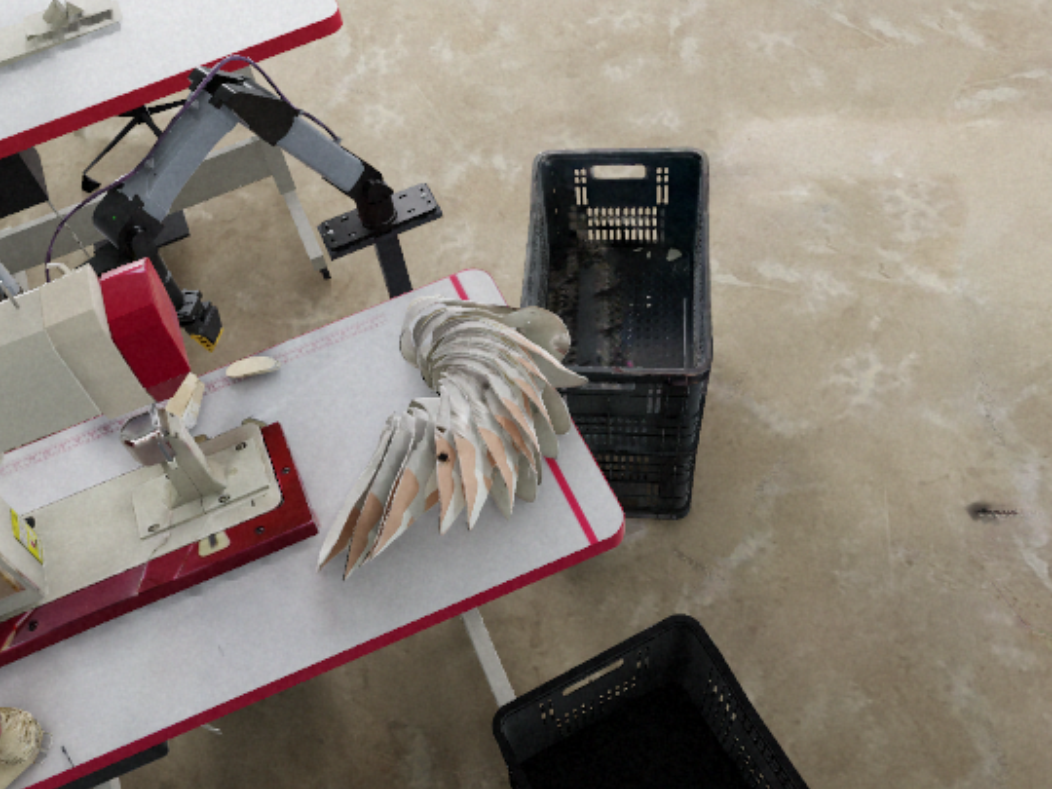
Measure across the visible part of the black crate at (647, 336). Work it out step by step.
Real span ≈ 62.5 cm
Edge pixels: (613, 148), (619, 453)
Apparent span = √((619 - 613)² + (453 - 148)²) = 305 px
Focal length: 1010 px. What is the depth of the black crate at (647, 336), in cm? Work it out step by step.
Distance from the camera = focal length · real span / apparent span = 1010 · 62.5 / 305 = 207.0 cm
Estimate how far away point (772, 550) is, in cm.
216.7
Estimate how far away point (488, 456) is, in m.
1.360
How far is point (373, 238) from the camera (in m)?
1.745
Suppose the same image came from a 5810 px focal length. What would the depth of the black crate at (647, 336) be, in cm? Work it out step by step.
Distance from the camera = focal length · real span / apparent span = 5810 · 62.5 / 305 = 1190.6 cm
